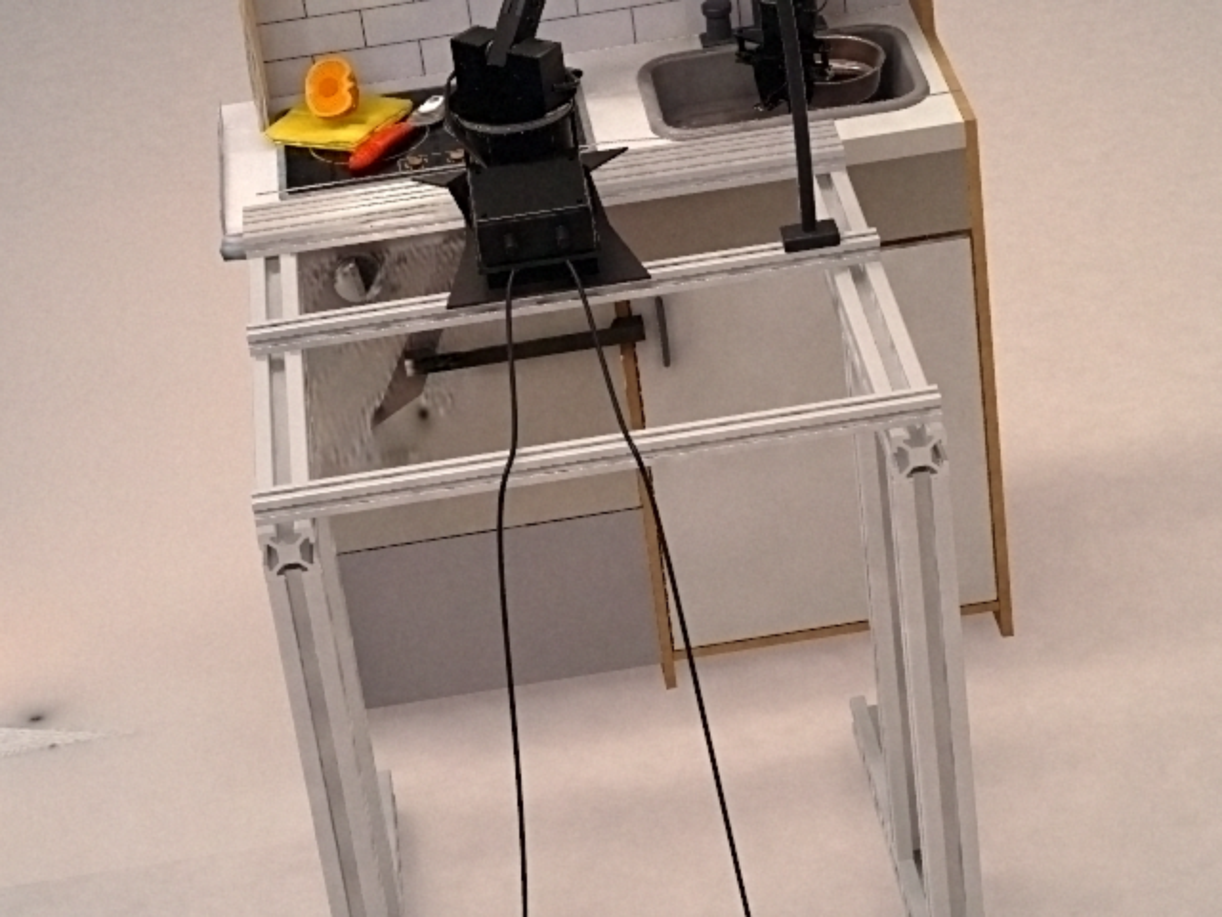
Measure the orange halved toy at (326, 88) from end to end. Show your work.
Physical size ~ 4.7 cm
Opposite edges: (305, 88), (358, 88)
Size in pixels = 358 - 305 = 53 px
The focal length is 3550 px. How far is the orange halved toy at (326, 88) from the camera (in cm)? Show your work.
Depth = focal length * physical size / size in pixels = 3550 * 4.7 / 53 = 314.8 cm
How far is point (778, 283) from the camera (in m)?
3.093
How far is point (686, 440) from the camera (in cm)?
251.8
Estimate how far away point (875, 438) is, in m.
2.768
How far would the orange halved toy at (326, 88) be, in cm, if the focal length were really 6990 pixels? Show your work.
Depth = focal length * physical size / size in pixels = 6990 * 4.7 / 53 = 619.9 cm
